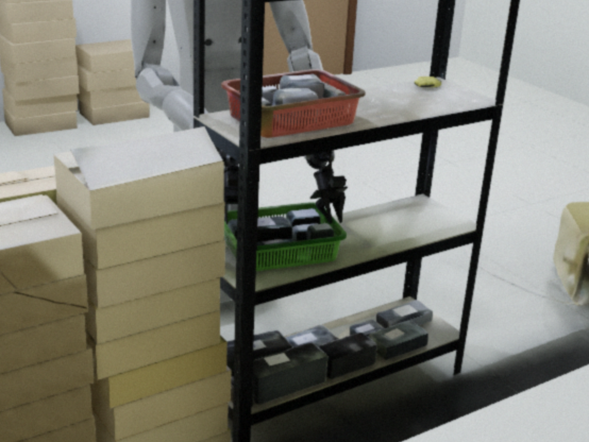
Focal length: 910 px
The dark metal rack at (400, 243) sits 281 centimetres from the camera.
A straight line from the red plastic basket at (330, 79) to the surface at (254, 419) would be 103 centimetres long.
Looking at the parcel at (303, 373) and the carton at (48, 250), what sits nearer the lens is the carton.
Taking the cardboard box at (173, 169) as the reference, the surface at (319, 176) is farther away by 54 centimetres.
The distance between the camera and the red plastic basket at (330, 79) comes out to 260 centimetres.
